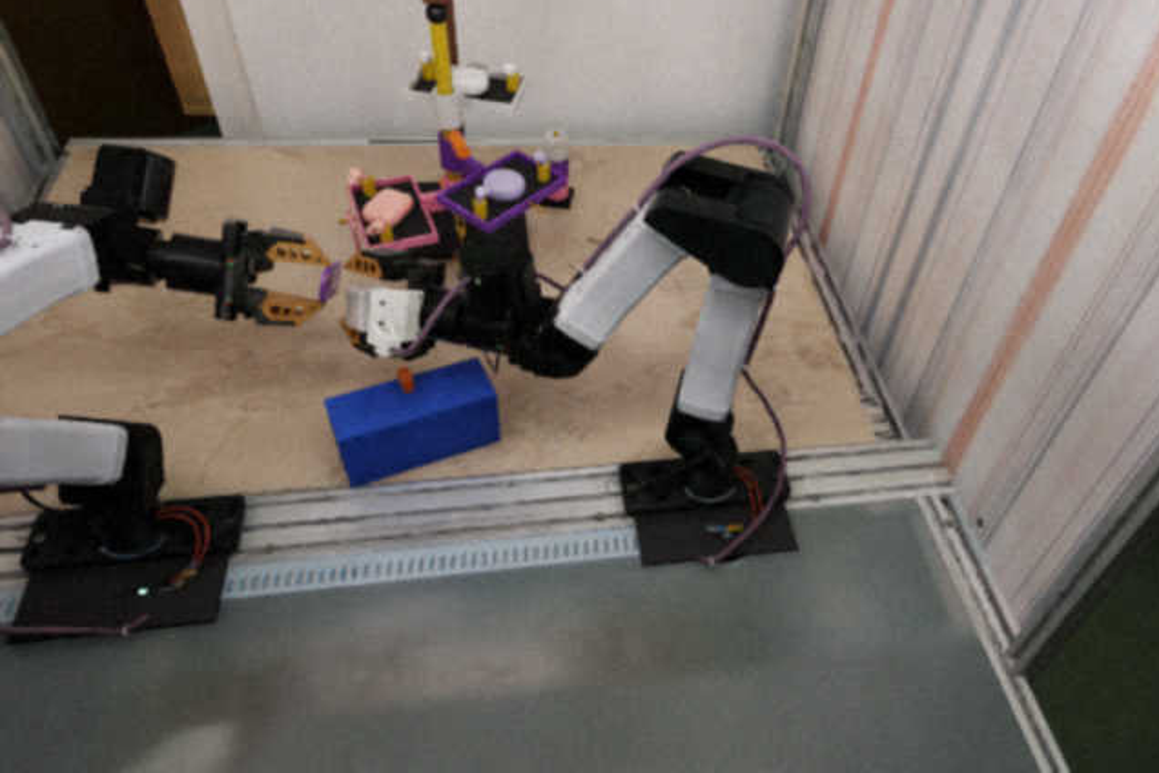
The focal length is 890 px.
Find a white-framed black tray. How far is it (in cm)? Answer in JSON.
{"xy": [509, 95], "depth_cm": 111.9}
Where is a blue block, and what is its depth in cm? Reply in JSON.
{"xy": [374, 423], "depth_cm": 96.7}
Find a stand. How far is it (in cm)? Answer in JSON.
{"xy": [447, 59], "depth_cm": 100.0}
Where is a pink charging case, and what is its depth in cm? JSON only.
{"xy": [394, 206], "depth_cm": 109.3}
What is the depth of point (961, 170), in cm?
105.6
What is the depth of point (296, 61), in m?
1.450
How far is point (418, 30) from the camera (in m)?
1.445
